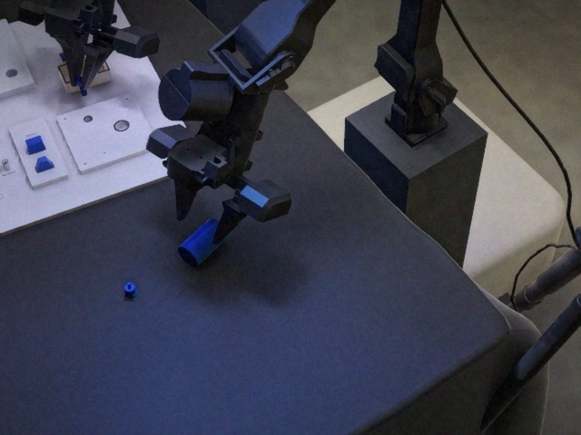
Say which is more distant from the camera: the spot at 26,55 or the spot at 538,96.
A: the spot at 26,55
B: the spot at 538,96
B
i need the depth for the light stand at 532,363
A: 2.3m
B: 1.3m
B
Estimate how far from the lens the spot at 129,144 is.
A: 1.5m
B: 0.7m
A
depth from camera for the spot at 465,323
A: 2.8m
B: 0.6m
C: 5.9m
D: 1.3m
D
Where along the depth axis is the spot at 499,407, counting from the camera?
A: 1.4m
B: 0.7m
A
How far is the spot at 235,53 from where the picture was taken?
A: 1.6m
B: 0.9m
A
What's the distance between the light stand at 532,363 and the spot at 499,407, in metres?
0.1m
